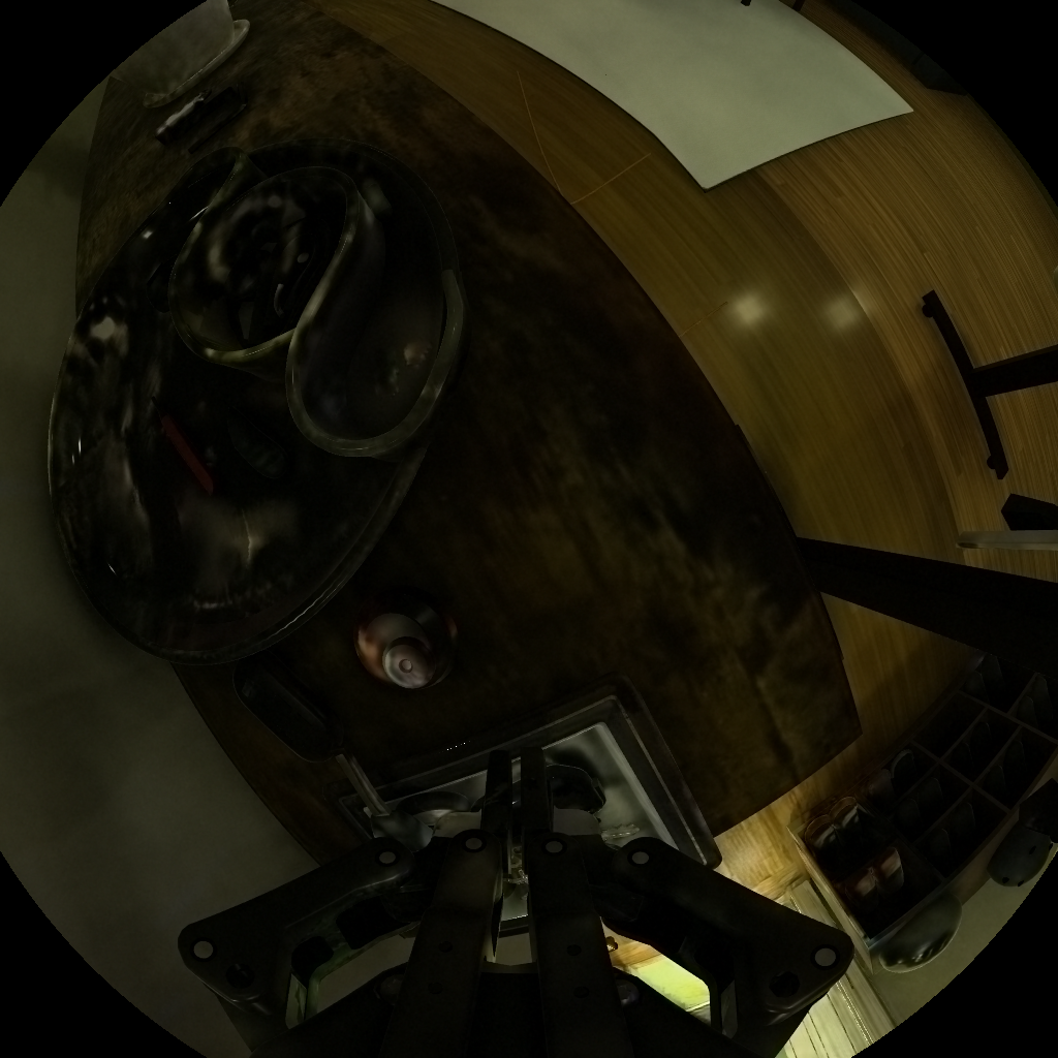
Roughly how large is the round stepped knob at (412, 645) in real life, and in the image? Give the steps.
Actual span: about 4.6 cm
Edge pixels: (366, 599), (445, 677)
Span in pixels = sqrt((445 - 366)^2 + (677 - 599)^2) = 111 px
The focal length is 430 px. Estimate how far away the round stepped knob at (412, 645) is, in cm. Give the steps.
Distance = focal length * actual span / span in pixels = 430 * 4.6 / 111 = 17.8 cm
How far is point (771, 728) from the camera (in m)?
0.181
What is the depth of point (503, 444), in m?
0.179
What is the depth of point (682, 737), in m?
0.184
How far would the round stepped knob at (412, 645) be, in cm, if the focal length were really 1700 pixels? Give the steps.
Distance = focal length * actual span / span in pixels = 1700 * 4.6 / 111 = 70.5 cm
